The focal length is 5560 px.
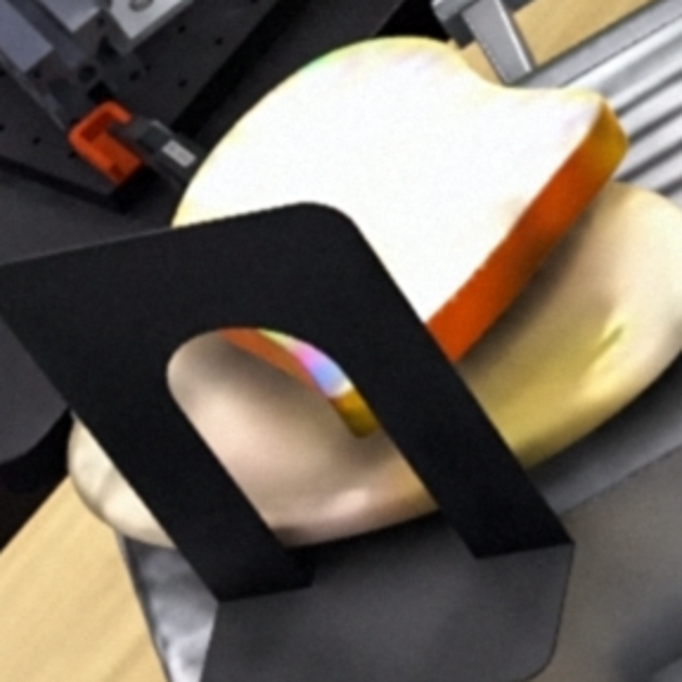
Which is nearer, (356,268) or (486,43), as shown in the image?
(356,268)

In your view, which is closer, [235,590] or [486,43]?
[235,590]

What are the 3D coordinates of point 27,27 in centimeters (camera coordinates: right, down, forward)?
(-13.5, -13.5, 239.8)

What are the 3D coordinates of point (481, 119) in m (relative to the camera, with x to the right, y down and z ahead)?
(0.043, -0.067, 1.689)

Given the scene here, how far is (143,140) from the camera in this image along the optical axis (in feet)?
7.67

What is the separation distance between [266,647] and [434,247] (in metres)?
0.13

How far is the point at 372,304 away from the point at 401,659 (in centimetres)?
12.3

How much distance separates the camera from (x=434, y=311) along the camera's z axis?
164.1cm

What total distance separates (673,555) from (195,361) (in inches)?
6.66

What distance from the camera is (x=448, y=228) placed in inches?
65.45

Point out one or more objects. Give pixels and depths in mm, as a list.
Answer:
- black stand [361, 614]: 1632 mm

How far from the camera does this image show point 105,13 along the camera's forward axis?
2383 mm

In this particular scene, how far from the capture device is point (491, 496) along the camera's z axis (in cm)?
160.1

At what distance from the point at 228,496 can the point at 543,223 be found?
12.9cm

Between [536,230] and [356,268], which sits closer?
[356,268]

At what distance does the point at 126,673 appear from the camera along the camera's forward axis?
2.06m

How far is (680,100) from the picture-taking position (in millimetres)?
1722

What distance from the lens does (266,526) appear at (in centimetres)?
163.1
